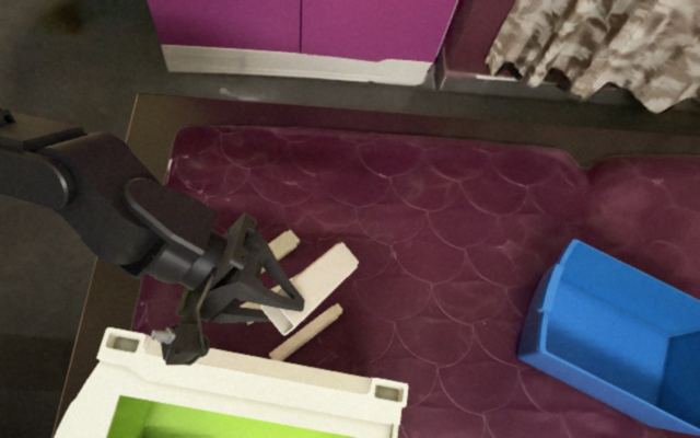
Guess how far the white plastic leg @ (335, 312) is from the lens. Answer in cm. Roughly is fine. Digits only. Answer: 99
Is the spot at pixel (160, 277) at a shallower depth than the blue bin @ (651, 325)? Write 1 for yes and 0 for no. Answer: 1
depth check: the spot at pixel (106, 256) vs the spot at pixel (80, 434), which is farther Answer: spot at pixel (80, 434)
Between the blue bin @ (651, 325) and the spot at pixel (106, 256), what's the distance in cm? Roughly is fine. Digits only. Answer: 107
